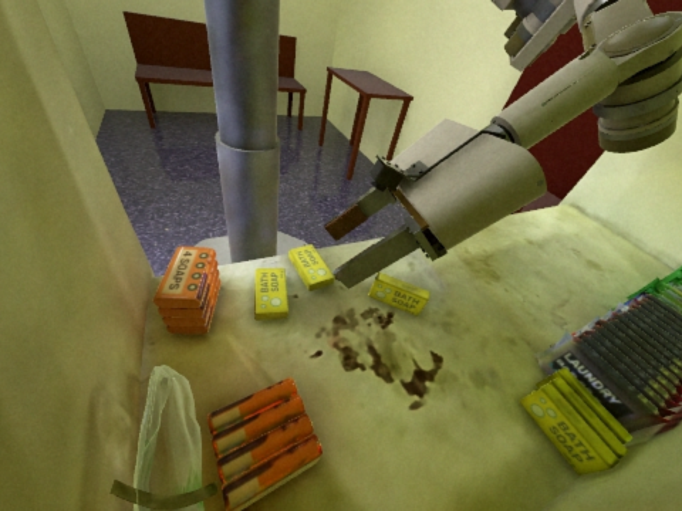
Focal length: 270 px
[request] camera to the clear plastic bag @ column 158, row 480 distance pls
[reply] In camera coordinates, the clear plastic bag @ column 158, row 480 has a depth of 13.8cm.
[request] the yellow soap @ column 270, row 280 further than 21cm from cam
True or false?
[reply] True
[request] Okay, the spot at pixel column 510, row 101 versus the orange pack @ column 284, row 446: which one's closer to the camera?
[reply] Depth-wise, of the spot at pixel column 510, row 101 and the orange pack @ column 284, row 446, the nearer is the orange pack @ column 284, row 446.
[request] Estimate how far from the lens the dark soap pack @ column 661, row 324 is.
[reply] The camera's distance to the dark soap pack @ column 661, row 324 comes out to 35.1cm.
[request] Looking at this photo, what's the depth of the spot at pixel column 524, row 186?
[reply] The distance between the lens and the spot at pixel column 524, row 186 is 20.4cm.
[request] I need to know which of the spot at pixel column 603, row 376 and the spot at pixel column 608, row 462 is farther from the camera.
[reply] Of the spot at pixel column 603, row 376 and the spot at pixel column 608, row 462, the camera is farther from the spot at pixel column 603, row 376.
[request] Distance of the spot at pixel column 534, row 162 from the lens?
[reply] Judging by eye, the spot at pixel column 534, row 162 is 19.7cm from the camera.
